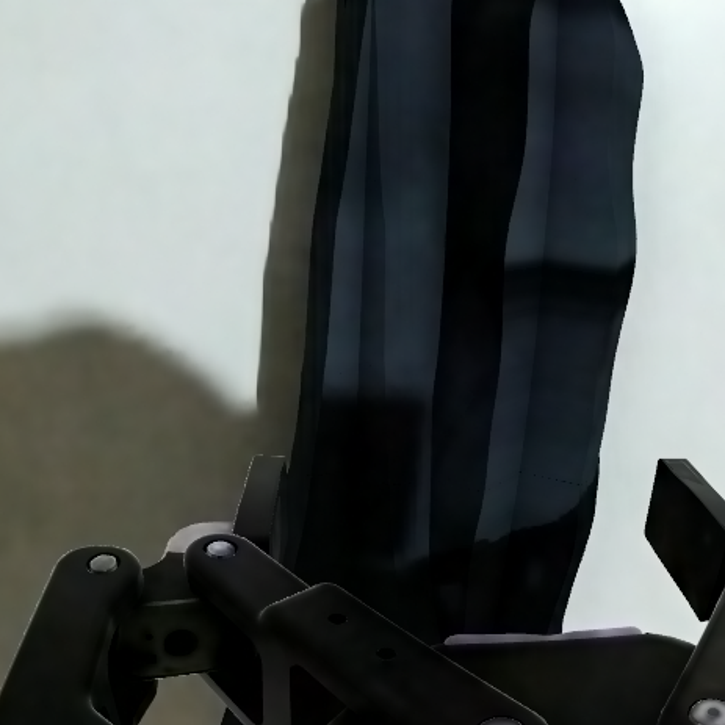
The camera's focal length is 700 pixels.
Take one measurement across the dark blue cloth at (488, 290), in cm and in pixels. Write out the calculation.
Actual size ≈ 7.4 cm
Endpoints: (308, 272), (627, 304)
Size in pixels = √((627 - 308)² + (304 - 272)²) = 321 px
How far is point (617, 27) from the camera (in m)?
0.13
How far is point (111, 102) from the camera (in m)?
0.18
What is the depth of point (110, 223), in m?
0.19
